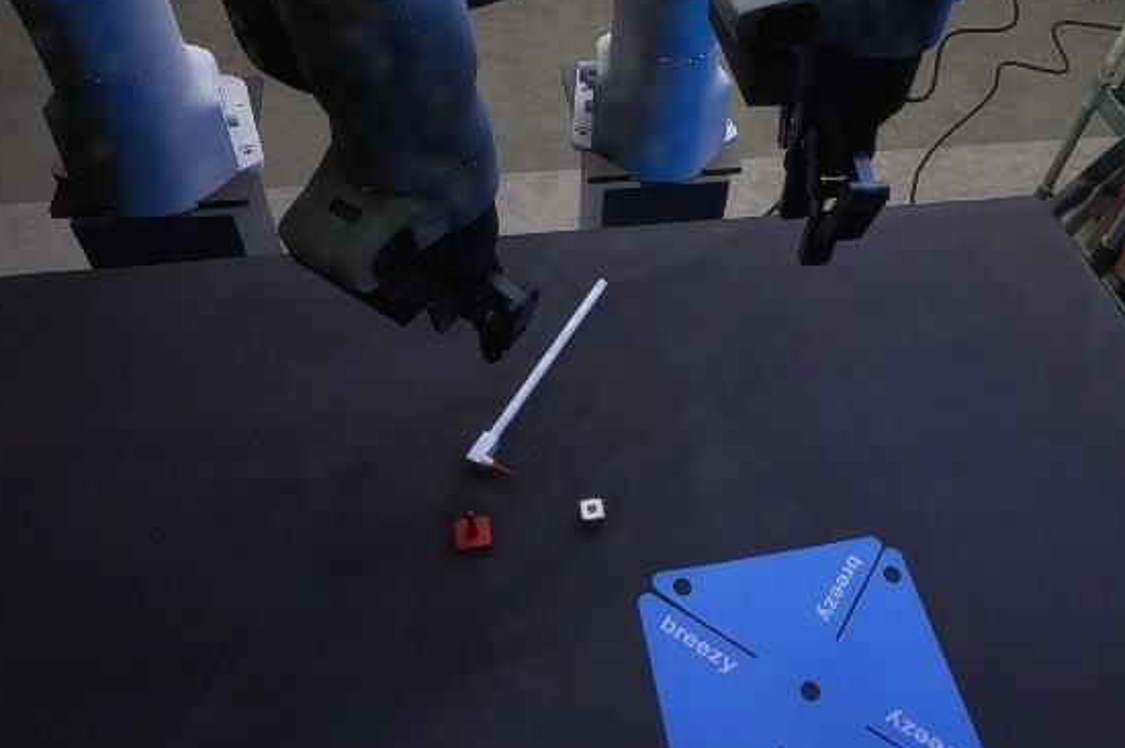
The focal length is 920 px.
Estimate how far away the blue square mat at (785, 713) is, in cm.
65.6
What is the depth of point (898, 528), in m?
0.74
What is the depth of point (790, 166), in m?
0.62
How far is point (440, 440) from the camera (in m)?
0.74
